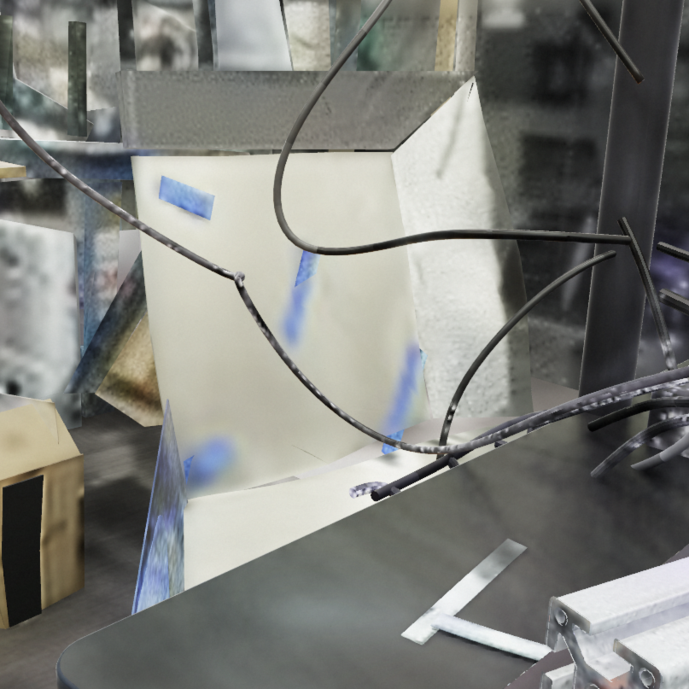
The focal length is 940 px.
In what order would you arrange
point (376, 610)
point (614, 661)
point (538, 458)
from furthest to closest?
1. point (538, 458)
2. point (376, 610)
3. point (614, 661)

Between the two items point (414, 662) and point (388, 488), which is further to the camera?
point (388, 488)

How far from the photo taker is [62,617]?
5.846ft

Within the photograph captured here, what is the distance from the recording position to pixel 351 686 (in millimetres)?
333

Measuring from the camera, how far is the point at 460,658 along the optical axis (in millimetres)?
352

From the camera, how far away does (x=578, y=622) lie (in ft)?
0.925

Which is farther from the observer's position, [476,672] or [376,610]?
[376,610]

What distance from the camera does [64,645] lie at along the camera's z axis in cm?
169.6

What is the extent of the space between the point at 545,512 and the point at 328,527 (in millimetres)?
112

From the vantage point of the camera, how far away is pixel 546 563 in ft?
1.394

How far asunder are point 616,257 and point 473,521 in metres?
0.217

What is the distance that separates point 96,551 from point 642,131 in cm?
173.4

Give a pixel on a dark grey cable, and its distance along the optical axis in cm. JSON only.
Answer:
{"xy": [329, 72], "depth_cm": 54.1}

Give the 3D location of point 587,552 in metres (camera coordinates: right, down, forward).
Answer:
(0.112, 0.096, 0.436)

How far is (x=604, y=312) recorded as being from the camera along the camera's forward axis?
0.601m

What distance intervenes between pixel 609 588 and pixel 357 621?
0.115 m

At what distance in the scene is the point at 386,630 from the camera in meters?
0.368

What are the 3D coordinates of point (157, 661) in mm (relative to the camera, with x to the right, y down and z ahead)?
(-68, 116, 342)
